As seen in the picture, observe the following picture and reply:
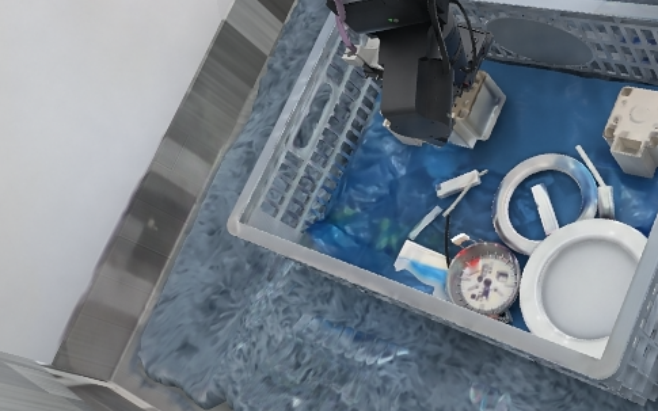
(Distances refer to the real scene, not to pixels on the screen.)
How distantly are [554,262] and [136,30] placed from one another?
633mm

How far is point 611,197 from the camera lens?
2.609 feet

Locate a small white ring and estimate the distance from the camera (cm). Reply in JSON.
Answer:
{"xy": [590, 187], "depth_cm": 83.4}

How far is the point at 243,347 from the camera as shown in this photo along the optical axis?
103.1 centimetres

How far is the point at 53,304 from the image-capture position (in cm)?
108.4

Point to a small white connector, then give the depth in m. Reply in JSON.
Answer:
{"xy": [470, 182], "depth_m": 0.926}

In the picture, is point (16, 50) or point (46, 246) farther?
point (46, 246)

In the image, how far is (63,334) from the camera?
110.5 centimetres

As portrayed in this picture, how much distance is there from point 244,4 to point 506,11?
48.1 centimetres

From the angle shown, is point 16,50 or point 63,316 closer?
point 16,50

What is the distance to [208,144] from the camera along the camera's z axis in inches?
47.46

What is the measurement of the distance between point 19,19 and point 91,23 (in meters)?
0.094

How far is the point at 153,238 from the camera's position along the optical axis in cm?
117.0

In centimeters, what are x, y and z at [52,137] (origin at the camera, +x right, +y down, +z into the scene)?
(-34.9, -8.6, 102.9)

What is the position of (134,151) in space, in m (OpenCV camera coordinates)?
(-0.268, -0.075, 1.123)

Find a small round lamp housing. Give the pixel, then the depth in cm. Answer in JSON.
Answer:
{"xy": [483, 263], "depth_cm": 87.6}

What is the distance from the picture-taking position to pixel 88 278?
1.115 meters

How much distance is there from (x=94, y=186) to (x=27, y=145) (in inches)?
4.34

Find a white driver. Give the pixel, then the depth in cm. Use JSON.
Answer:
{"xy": [543, 198], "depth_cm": 86.5}

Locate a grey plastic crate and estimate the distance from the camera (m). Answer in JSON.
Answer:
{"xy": [542, 41], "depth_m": 0.877}

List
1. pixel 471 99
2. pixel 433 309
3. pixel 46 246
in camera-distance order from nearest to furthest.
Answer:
pixel 433 309
pixel 471 99
pixel 46 246

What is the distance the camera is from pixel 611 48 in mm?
892
